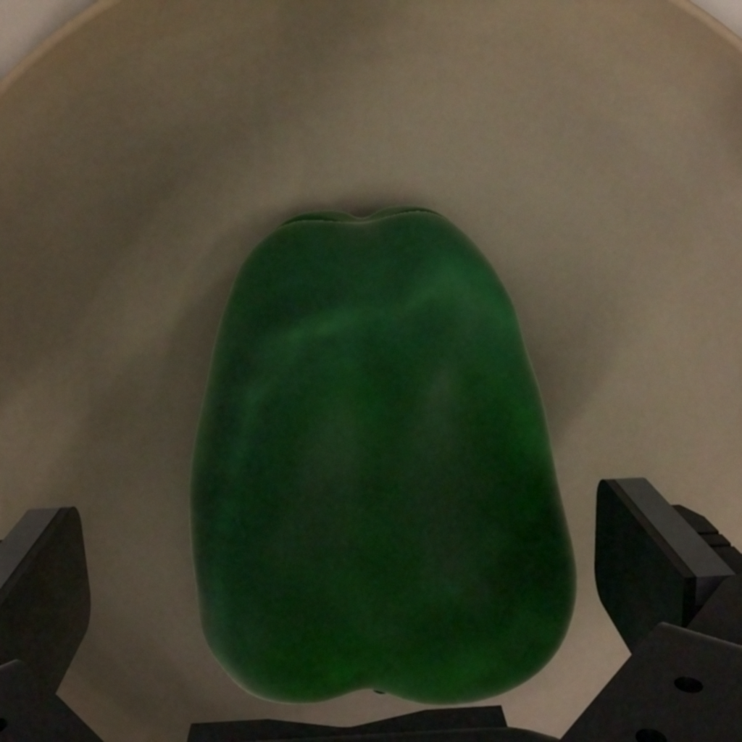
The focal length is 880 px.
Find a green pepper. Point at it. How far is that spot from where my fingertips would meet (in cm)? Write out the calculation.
Where the fingertips would meet: pixel (342, 530), depth ≈ 15.4 cm
Green pepper: pixel (432, 463), depth ≈ 14.7 cm
Ahead = object depth − fingertip depth = 14.7 − 15.4 = -0.7 cm
Right of the fingertips ≈ 1.5 cm
Down from the fingertips ≈ -1.2 cm
Distance = √(ahead² + right² + down²) = √((-0.7)² + 1.5² + (-1.2)²) = 2.0 cm
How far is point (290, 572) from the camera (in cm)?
15.1
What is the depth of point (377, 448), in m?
0.146
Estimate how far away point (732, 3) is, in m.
0.193
